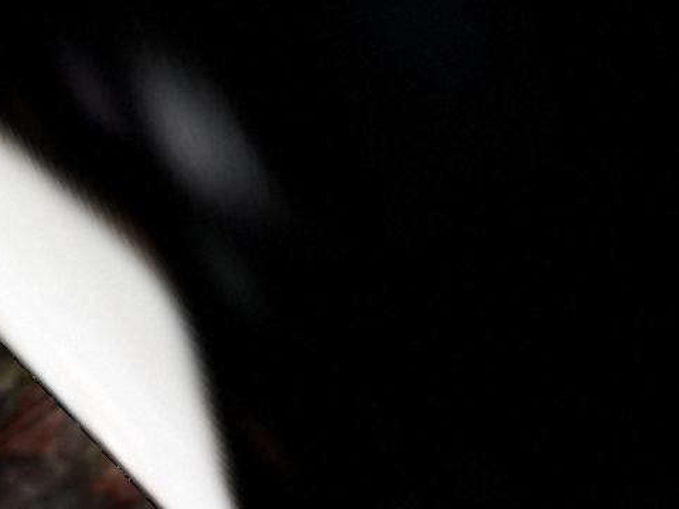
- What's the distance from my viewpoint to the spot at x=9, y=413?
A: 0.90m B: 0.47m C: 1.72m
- C
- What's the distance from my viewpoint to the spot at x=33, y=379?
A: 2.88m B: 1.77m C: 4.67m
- B
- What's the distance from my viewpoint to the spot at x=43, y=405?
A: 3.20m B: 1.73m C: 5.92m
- B
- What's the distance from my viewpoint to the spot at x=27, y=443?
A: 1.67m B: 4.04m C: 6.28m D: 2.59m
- A
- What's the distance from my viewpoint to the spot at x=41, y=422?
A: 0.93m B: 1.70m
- B
